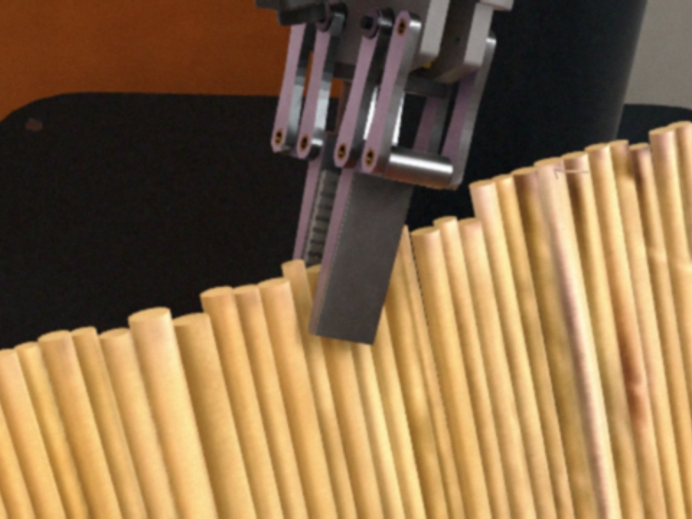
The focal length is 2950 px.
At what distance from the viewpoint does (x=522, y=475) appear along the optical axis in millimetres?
1043

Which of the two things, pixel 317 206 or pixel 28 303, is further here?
pixel 28 303

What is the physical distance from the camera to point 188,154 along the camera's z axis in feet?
6.224

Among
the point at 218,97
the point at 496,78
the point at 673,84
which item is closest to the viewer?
the point at 496,78

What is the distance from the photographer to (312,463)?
1.004 metres

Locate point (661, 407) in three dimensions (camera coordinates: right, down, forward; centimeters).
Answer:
(11.4, 5.3, 106.8)

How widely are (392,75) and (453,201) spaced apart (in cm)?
61.7

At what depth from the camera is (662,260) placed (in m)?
1.061

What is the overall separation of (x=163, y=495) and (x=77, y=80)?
3.405ft

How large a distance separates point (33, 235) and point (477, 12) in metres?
0.892

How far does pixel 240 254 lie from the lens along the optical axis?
1.832 meters

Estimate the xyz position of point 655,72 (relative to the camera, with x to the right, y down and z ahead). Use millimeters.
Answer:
(231, -139, 2202)

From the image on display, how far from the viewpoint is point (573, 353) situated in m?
1.052

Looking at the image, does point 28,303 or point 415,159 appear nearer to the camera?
point 415,159

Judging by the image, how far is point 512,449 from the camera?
1.040 meters

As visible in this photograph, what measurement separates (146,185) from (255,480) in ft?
2.920

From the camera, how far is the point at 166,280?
180.7 centimetres

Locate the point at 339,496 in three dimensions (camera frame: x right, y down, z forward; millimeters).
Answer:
(-2, 81, 1014)

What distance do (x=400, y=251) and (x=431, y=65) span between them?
0.070 meters

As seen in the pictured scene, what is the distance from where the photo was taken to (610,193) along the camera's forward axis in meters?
1.048

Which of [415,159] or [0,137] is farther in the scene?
[0,137]

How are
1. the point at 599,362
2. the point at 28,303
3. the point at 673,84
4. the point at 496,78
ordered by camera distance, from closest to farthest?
1. the point at 599,362
2. the point at 496,78
3. the point at 28,303
4. the point at 673,84

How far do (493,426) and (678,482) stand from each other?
0.082m
